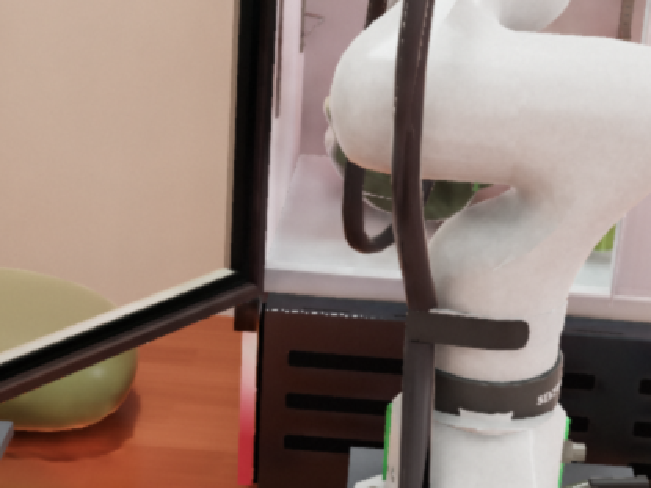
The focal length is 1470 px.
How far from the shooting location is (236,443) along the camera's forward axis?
2.114 m

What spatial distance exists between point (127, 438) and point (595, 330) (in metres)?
0.728

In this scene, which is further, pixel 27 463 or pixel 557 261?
pixel 27 463

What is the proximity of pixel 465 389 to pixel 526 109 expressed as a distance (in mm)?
217

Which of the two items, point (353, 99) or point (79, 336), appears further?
point (79, 336)

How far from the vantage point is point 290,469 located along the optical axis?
1.836 m

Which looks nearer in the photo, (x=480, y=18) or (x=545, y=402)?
(x=480, y=18)

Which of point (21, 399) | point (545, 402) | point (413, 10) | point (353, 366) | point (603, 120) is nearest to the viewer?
point (413, 10)

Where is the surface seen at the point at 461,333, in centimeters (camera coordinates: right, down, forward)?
(9.9, 6.5, 106.3)

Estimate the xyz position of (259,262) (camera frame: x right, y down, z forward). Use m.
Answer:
(-0.078, 0.022, 1.728)

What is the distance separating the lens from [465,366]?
1076mm

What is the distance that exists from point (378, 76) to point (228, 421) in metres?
1.239

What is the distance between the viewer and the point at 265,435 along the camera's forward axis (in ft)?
5.971

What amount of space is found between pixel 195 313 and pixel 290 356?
0.535 feet

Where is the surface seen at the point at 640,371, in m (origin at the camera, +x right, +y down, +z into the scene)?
(0.377, 0.152, 1.747)

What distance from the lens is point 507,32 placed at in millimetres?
1030

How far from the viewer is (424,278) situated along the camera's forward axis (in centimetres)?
103.8

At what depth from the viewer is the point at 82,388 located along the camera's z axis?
2.010m

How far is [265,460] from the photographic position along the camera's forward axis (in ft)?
6.015

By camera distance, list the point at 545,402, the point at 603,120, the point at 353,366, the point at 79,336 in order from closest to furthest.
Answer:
the point at 603,120 → the point at 545,402 → the point at 79,336 → the point at 353,366

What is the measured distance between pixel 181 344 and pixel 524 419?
4.478 ft

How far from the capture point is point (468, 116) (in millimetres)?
1000

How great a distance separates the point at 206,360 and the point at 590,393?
30.63 inches
